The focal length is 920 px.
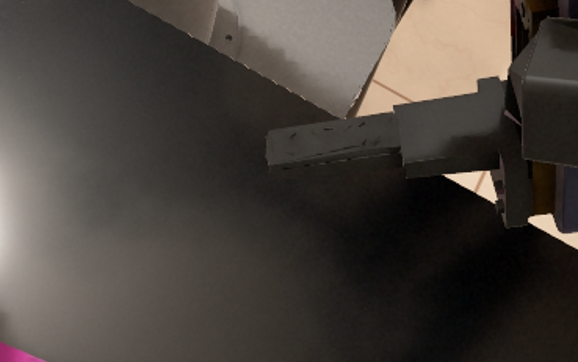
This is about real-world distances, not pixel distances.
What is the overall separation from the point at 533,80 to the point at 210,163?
0.377m

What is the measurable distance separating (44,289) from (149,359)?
2.70 inches

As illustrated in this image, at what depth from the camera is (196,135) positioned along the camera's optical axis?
564 millimetres

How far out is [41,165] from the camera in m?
0.528

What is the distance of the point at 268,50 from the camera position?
3.727ft

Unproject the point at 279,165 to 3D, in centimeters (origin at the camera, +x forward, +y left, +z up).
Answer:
(26.6, 0.3, 0.5)

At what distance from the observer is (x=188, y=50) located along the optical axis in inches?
23.32

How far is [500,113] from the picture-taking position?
0.267 m

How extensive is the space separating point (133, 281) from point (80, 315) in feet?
0.116

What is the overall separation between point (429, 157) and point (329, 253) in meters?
0.294

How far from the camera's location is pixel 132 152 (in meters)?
0.547

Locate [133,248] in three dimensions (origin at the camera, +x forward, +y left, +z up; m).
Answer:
(0.520, 0.088, -0.038)

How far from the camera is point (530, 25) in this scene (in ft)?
0.732

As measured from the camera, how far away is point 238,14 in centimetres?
115.1

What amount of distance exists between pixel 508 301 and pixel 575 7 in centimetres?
37.6

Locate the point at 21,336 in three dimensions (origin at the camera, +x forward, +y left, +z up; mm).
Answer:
(480, 141, -82)

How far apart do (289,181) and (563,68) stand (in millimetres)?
375

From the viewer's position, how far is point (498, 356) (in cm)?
54.7
